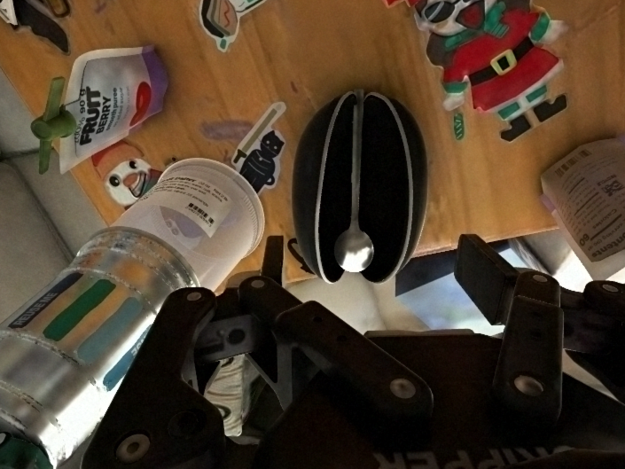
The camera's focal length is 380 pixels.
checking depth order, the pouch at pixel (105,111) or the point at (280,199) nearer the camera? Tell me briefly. The pouch at pixel (105,111).
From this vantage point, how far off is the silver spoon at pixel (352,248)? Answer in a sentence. It's roughly 32.8 cm from the lens.
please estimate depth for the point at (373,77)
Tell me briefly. Around 28.9 cm.
